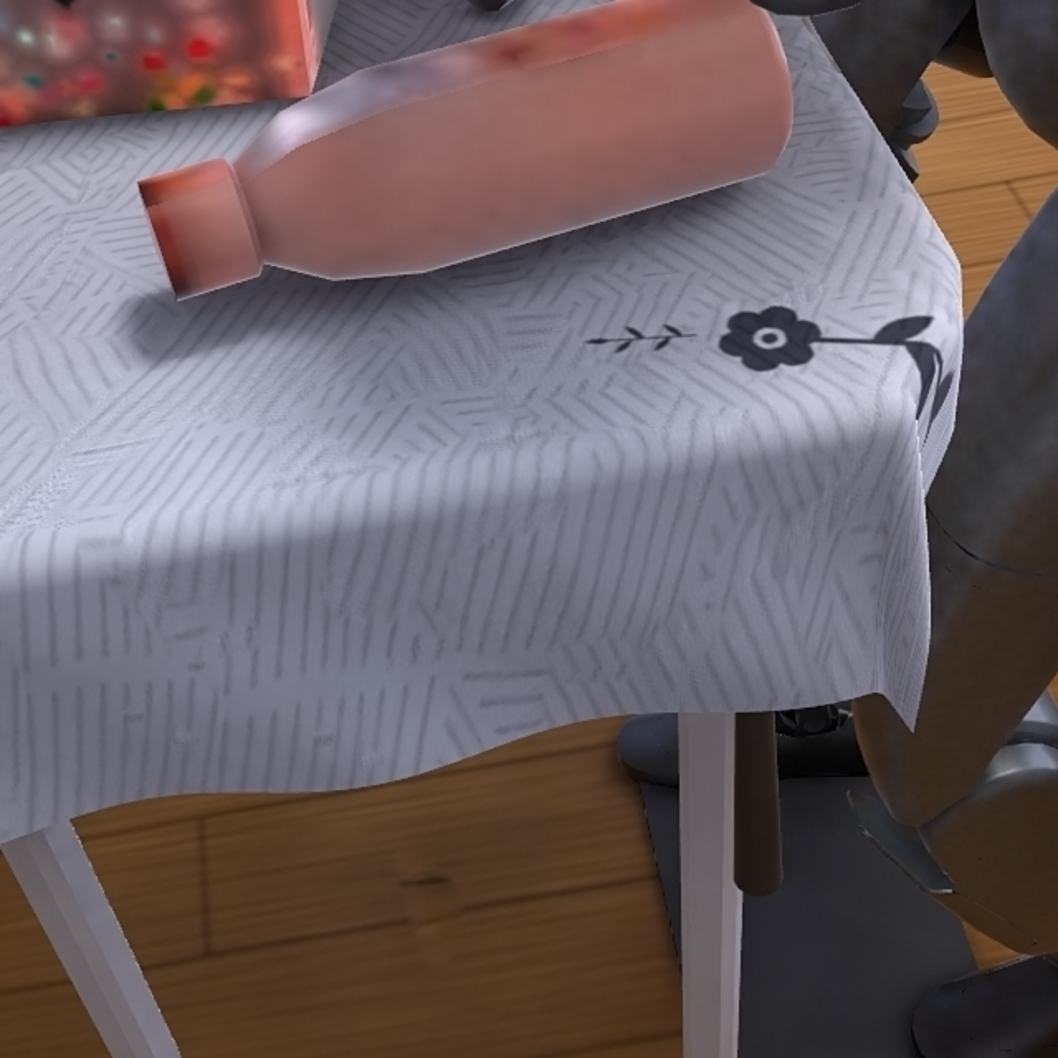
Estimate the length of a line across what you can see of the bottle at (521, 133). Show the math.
Real span ~ 17.7 cm
Opposite edges: (152, 239), (786, 58)
Apparent span = sqrt((786 - 152)**2 + (239 - 58)**2) = 659 px
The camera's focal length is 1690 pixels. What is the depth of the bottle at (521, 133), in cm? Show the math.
Depth = focal length * real span / apparent span = 1690 * 17.7 / 659 = 45.4 cm
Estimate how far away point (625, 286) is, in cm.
47.0
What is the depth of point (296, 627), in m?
0.451
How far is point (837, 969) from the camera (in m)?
1.131
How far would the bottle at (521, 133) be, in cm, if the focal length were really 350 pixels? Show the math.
Depth = focal length * real span / apparent span = 350 * 17.7 / 659 = 9.4 cm
